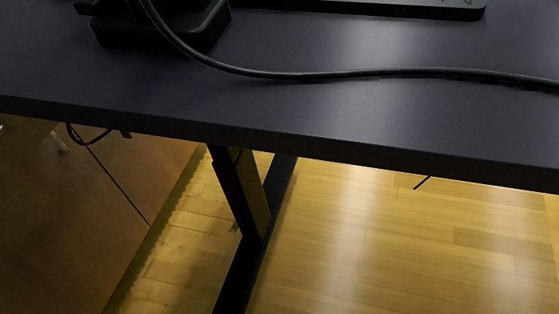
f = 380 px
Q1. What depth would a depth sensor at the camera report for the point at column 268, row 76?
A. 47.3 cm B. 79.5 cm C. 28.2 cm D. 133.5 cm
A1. C

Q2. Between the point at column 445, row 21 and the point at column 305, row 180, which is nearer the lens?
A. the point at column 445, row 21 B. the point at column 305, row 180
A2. A

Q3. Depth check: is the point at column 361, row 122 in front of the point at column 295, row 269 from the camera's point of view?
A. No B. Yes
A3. B

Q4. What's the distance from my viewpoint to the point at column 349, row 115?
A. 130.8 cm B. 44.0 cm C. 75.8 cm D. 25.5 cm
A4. D

